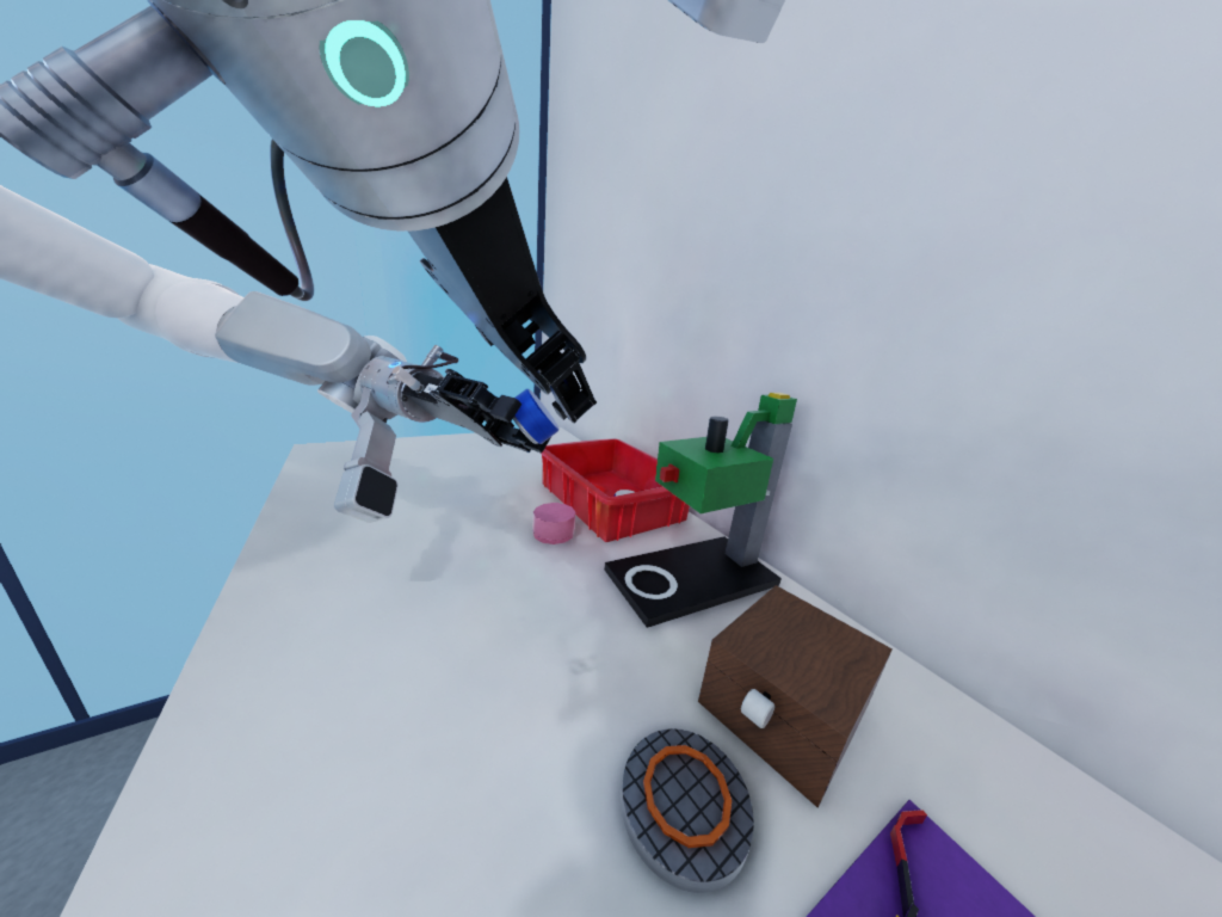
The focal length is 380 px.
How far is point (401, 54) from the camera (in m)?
0.066
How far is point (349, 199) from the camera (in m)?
0.090
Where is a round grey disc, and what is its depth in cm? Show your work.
Location: (682, 830)
Edges: (630, 838), (743, 782)
Apparent size = sqrt((743 - 630)^2 + (838 - 782)^2) = 126 px
Real size: about 8.3 cm
Depth = focal length * real size / apparent size = 380 * 8.3 / 126 = 25.0 cm
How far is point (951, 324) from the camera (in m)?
0.339
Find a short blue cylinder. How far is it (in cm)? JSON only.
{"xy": [537, 413], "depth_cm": 30.0}
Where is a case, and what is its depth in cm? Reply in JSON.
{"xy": [784, 693], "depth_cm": 26.1}
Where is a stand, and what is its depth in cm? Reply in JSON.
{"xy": [718, 566], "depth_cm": 49.3}
